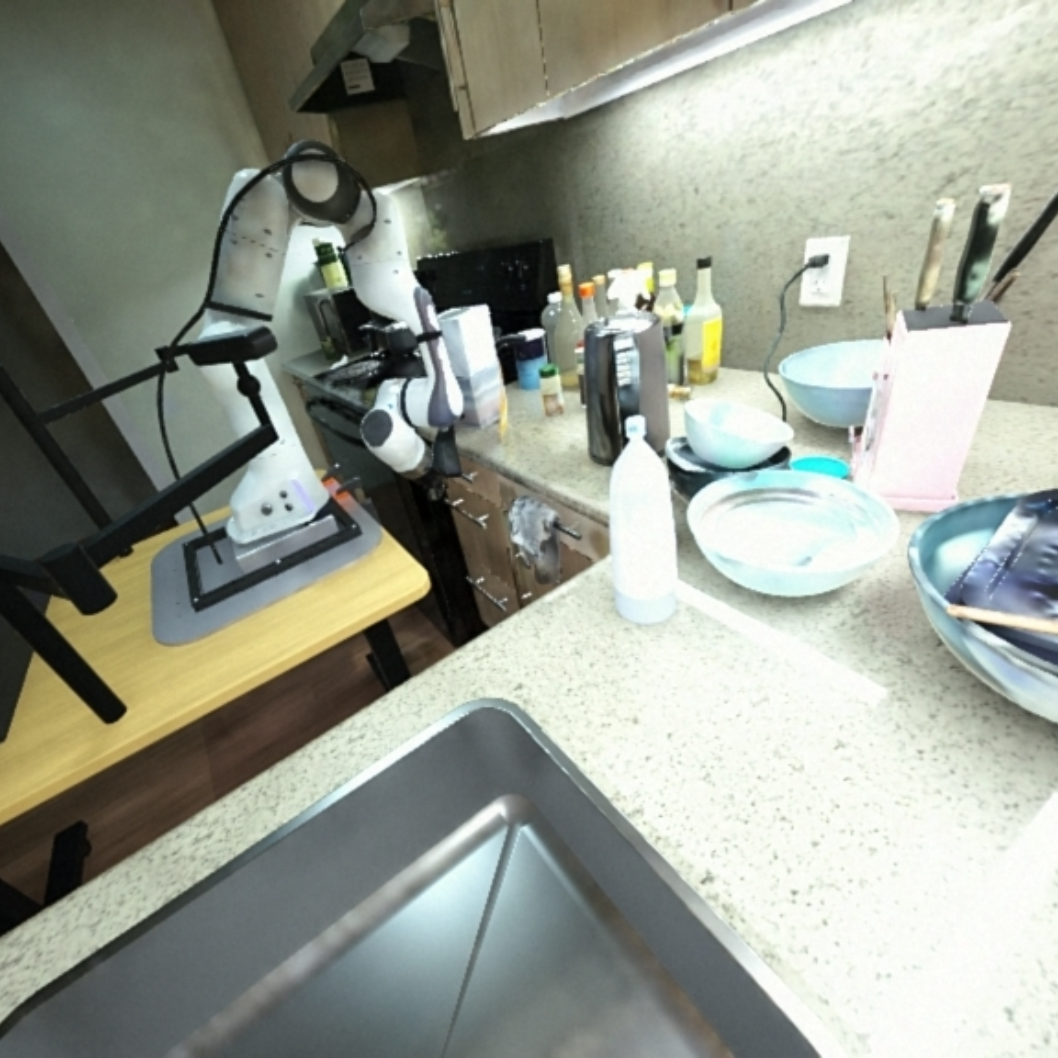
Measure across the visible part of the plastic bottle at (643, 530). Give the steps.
Physical size: about 6.5 cm
Edge pixels: (609, 530), (673, 530)
Size in pixels = 673 - 609 = 64 px
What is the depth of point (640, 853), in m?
0.409
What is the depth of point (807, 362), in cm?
93.9
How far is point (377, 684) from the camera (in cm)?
179.3
